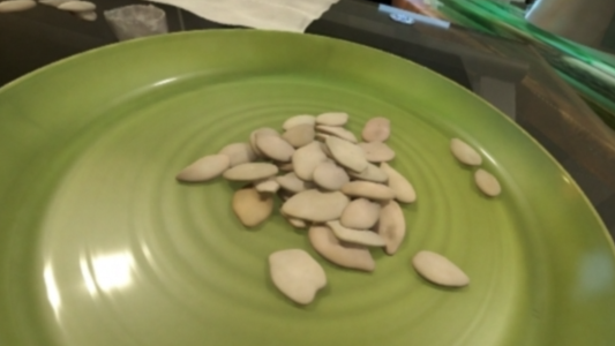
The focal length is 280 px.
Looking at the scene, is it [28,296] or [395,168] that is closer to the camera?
[28,296]

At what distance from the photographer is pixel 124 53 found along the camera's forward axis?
0.124 m

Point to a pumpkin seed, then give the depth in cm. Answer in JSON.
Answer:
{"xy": [287, 275], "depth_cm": 7.1}

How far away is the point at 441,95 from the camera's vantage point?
0.143 m

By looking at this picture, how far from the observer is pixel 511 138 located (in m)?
0.115

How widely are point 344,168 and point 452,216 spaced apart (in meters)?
0.044

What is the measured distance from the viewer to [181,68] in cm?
14.0

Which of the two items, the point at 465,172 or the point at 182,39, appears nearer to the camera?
the point at 465,172

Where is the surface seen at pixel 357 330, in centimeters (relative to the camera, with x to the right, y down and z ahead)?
(1.3, 4.0, 6.4)

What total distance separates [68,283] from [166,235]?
0.022m

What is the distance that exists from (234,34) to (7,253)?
0.121 metres

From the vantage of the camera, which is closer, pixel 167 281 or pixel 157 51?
pixel 167 281

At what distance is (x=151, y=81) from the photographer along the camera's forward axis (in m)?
0.132

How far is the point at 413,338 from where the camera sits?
0.207ft

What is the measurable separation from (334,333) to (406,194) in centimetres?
5.4

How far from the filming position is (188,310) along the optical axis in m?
0.067

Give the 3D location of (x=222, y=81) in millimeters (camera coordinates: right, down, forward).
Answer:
(-39, -44, 148)

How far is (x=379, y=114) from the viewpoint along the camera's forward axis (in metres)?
0.143
